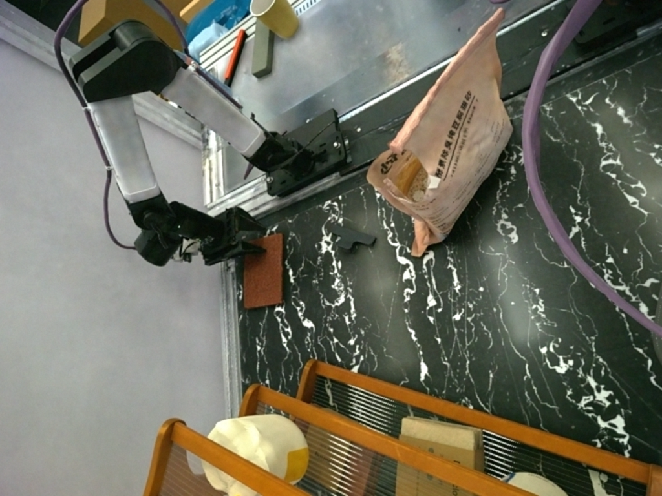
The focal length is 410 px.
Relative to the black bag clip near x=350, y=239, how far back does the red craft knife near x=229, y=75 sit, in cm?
33.5 cm.
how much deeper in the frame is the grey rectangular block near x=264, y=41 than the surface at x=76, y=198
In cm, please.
25.4 cm.
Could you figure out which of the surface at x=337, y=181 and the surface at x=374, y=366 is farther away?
The surface at x=337, y=181.
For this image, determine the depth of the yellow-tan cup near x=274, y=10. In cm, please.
94.0 cm.
